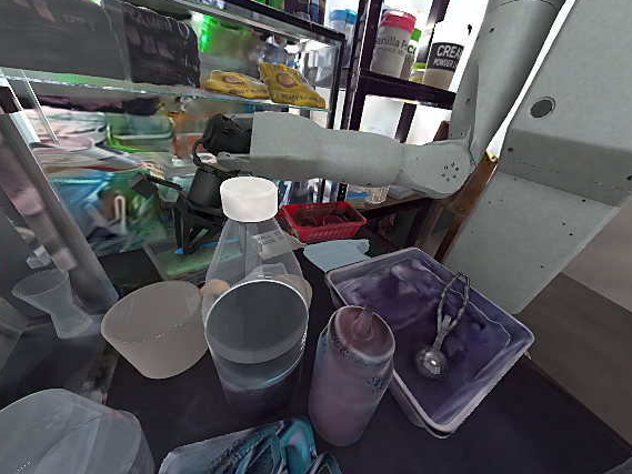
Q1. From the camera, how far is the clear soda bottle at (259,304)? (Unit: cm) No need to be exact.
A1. 15 centimeters

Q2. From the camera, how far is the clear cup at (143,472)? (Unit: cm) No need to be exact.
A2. 19 centimeters

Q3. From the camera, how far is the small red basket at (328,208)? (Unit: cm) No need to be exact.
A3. 62 centimeters

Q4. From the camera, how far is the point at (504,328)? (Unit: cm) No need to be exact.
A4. 34 centimeters

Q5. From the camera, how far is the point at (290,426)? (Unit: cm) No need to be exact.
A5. 23 centimeters

